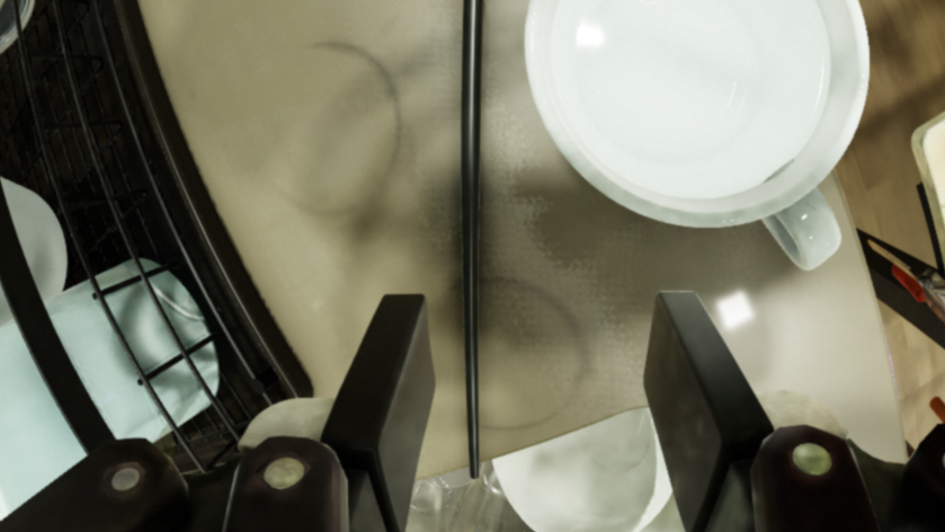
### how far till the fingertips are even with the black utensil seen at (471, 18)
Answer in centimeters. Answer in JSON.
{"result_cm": 11.7}

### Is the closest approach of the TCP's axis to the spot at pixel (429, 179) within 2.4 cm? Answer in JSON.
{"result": false}

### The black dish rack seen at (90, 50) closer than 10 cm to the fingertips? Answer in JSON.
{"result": false}

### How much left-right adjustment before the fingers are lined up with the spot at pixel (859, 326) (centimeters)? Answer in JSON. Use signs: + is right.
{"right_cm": 14.7}

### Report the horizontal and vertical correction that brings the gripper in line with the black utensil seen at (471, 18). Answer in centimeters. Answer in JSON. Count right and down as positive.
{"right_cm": -2.2, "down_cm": -5.8}

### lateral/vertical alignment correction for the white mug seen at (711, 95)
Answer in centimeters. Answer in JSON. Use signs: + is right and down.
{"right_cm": 4.9, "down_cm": -3.7}

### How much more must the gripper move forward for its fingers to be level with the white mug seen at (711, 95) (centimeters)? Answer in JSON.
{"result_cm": 5.6}

